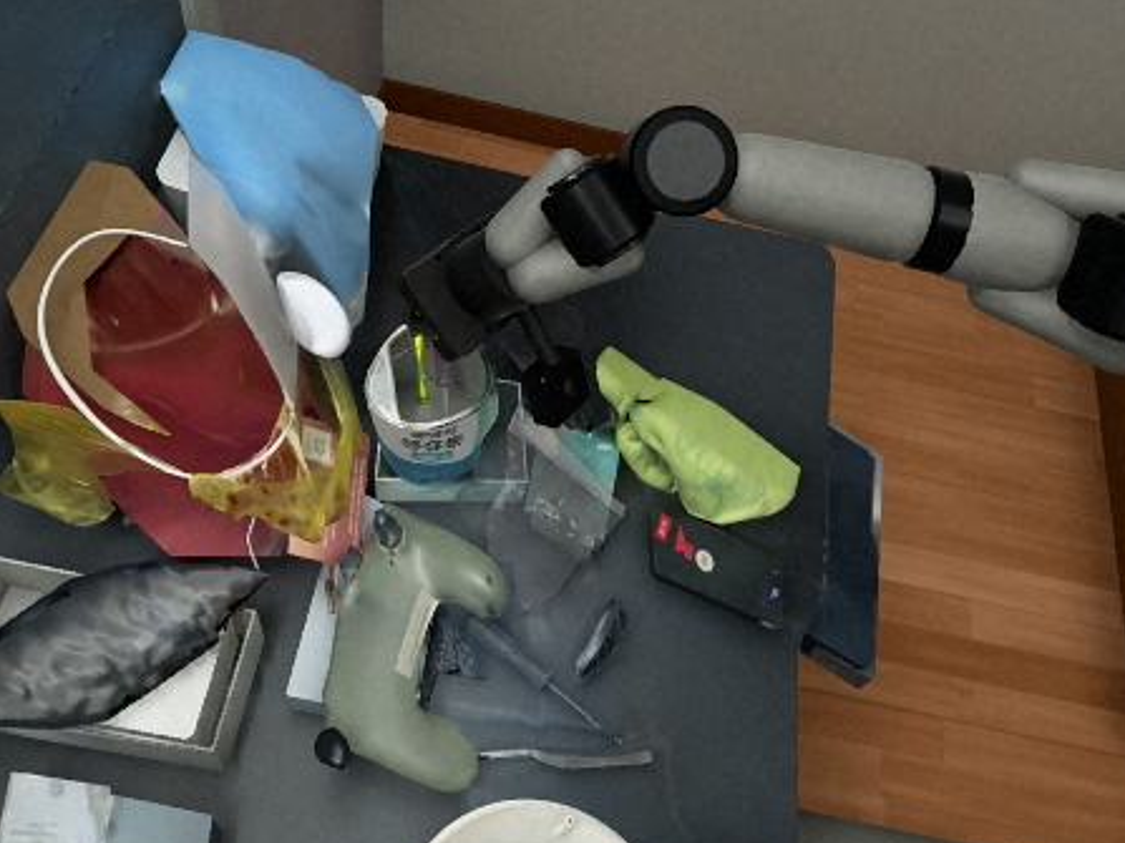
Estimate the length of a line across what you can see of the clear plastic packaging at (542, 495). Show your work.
Actual size ≈ 9.8 cm
Endpoints: (488, 543), (581, 462)
Apparent size = √((581 - 488)² + (543 - 462)²) = 123 px
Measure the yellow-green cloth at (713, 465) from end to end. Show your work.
Actual size ≈ 18.5 cm
Endpoints: (599, 385), (776, 510)
Apparent size = √((776 - 599)² + (510 - 385)²) = 217 px
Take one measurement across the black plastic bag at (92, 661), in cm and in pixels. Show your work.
Actual size ≈ 9.4 cm
Endpoints: (47, 594), (124, 709)
Apparent size = √((124 - 47)² + (709 - 594)²) = 138 px
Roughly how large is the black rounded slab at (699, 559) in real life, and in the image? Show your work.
Actual size ≈ 11.9 cm
Endpoints: (647, 536), (782, 596)
Apparent size = √((782 - 647)² + (596 - 536)²) = 148 px
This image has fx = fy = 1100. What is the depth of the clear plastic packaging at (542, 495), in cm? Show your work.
Distance from the camera = focal length × actual size / apparent size = 1100 × 9.8 / 123 = 87.6 cm
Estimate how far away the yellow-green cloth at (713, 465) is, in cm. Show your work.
Distance from the camera = focal length × actual size / apparent size = 1100 × 18.5 / 217 = 93.8 cm
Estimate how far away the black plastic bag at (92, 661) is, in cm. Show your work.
Distance from the camera = focal length × actual size / apparent size = 1100 × 9.4 / 138 = 74.9 cm
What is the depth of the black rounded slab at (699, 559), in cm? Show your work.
Distance from the camera = focal length × actual size / apparent size = 1100 × 11.9 / 148 = 88.4 cm
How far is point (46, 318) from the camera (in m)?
0.80
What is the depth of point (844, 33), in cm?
180.9
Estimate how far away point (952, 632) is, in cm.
170.3
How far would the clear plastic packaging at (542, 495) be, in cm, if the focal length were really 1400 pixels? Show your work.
Distance from the camera = focal length × actual size / apparent size = 1400 × 9.8 / 123 = 111.5 cm
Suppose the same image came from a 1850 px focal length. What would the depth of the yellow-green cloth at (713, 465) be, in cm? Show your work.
Distance from the camera = focal length × actual size / apparent size = 1850 × 18.5 / 217 = 157.7 cm
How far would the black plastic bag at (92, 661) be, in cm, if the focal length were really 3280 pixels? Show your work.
Distance from the camera = focal length × actual size / apparent size = 3280 × 9.4 / 138 = 223.4 cm
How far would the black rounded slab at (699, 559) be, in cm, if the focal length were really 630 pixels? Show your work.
Distance from the camera = focal length × actual size / apparent size = 630 × 11.9 / 148 = 50.7 cm
